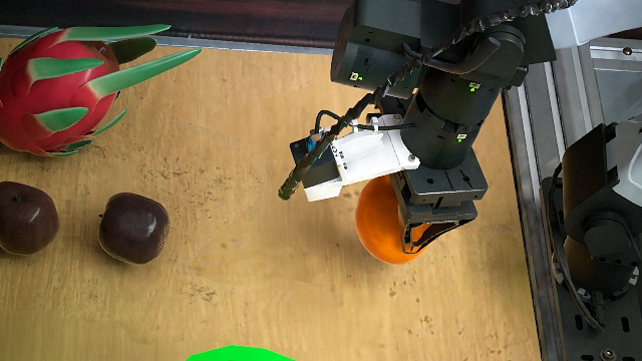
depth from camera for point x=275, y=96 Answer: 1.59 metres
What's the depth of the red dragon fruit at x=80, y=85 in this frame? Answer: 1.44 metres
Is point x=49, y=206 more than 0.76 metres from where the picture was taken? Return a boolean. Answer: true
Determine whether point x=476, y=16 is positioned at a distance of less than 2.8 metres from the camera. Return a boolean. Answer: true
